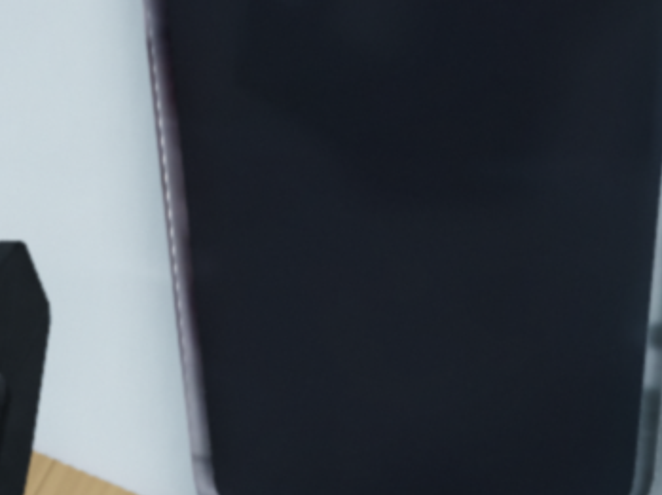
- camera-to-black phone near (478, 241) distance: 16.9 cm
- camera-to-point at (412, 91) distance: 15.9 cm
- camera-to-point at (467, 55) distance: 15.5 cm
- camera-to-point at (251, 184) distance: 16.8 cm
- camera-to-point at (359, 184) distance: 16.6 cm
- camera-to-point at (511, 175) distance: 16.4 cm
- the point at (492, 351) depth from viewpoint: 17.8 cm
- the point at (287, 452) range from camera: 19.1 cm
